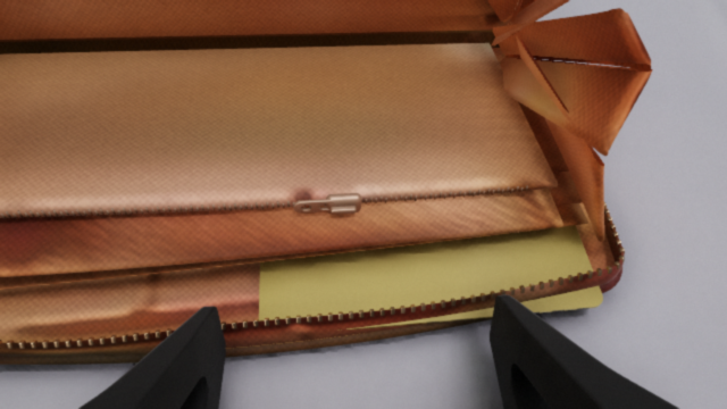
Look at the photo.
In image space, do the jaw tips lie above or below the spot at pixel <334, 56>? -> The jaw tips appear below the spot at pixel <334, 56> in the photo.
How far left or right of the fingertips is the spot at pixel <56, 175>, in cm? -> For the spot at pixel <56, 175>: 7.3 centimeters to the left.
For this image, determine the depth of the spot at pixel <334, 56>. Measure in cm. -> Looks like 15.9 centimeters.
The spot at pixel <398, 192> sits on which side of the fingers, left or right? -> Going by the photo, right.
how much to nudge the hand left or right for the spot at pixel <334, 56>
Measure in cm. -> Should be 0.5 centimeters to the left.
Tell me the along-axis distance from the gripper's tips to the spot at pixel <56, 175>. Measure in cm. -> Around 2.7 centimeters to go.
